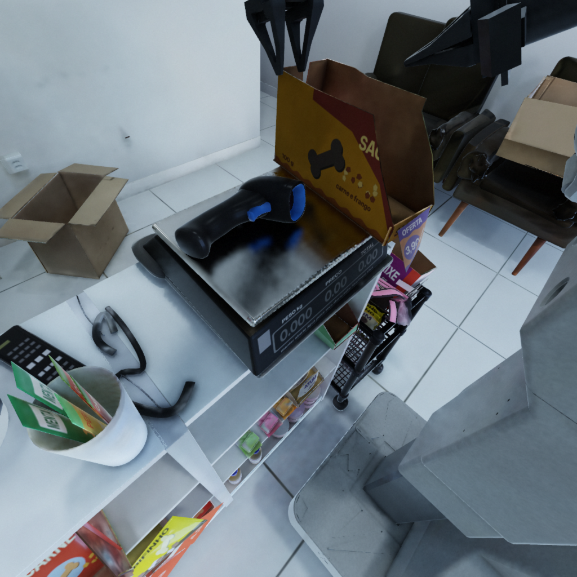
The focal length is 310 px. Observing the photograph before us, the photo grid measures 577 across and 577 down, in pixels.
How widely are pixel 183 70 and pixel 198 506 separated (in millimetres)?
2186

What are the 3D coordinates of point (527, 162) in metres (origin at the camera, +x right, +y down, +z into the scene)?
(1.225, -0.647, 1.569)

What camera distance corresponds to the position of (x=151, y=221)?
6.298 feet

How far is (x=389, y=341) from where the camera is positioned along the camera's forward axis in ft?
3.60

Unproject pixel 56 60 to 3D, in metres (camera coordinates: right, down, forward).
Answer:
(-1.074, -1.059, 1.416)

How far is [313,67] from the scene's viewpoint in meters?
0.49

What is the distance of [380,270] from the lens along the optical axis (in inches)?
21.29

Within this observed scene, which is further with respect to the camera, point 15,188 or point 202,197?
point 202,197

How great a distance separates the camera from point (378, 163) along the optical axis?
15.19 inches

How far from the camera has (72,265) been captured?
153.0 centimetres

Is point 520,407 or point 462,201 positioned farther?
point 462,201

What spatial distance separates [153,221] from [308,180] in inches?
66.20

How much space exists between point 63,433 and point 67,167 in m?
1.83

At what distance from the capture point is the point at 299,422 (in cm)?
121.1

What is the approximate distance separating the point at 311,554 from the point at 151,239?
109.5 cm

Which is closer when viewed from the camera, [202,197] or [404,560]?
[404,560]

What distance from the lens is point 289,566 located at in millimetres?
956
